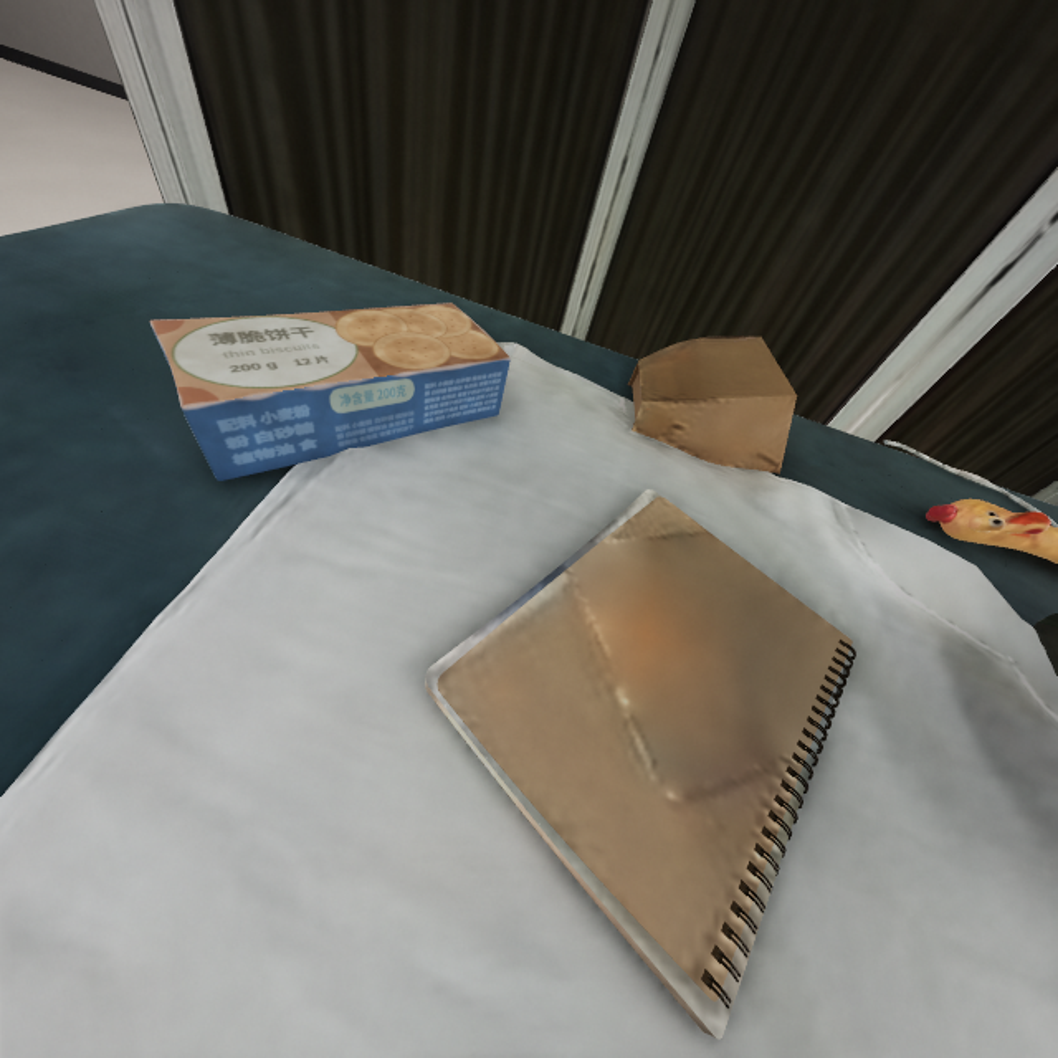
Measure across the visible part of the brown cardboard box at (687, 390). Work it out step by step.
Real size ≈ 14.8 cm
Opposite edges: (630, 379), (793, 412)
Apparent size = √((793 - 630)² + (412 - 379)²) = 166 px
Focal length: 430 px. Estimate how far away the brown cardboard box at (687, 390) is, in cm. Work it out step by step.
Depth = focal length · real size / apparent size = 430 · 14.8 / 166 = 38.3 cm
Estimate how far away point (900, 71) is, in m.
0.453
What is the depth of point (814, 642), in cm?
25.7
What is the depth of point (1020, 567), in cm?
38.3
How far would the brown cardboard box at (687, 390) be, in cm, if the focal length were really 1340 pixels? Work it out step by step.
Depth = focal length · real size / apparent size = 1340 · 14.8 / 166 = 119.5 cm
